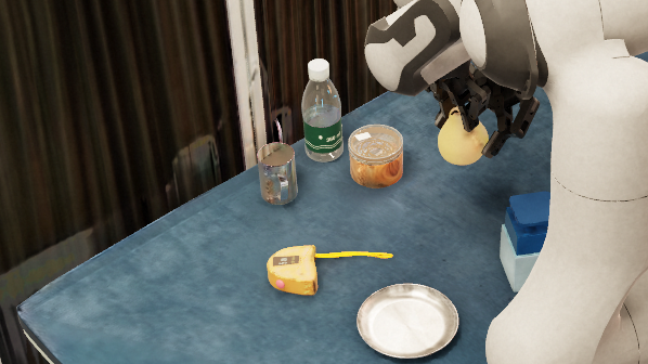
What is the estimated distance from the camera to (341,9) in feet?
7.570

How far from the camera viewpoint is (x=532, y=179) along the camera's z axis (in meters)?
2.026

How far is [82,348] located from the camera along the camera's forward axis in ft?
5.938

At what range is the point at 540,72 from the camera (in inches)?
46.22

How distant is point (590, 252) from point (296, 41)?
1.086 metres

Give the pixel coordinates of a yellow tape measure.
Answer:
[296, 278]

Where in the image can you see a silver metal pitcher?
[273, 187]

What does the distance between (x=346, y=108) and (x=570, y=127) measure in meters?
1.309

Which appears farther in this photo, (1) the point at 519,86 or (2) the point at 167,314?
(2) the point at 167,314

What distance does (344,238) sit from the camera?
1.948 m

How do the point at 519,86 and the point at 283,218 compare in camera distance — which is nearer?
the point at 519,86

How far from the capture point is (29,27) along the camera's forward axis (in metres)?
1.785

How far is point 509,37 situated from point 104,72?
0.886 m

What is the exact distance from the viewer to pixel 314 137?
6.716 feet

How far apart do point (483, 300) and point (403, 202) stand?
0.767ft

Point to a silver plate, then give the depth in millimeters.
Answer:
(384, 327), 1807 millimeters

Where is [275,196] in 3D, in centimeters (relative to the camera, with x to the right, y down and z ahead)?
(-7.3, 2.2, 199.8)

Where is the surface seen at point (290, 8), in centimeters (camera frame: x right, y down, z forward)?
(-5.4, -28.4, 216.8)

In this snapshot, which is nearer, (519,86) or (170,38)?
(519,86)

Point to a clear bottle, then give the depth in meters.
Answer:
[326,128], 2.034 meters

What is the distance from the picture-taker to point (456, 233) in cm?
194.4
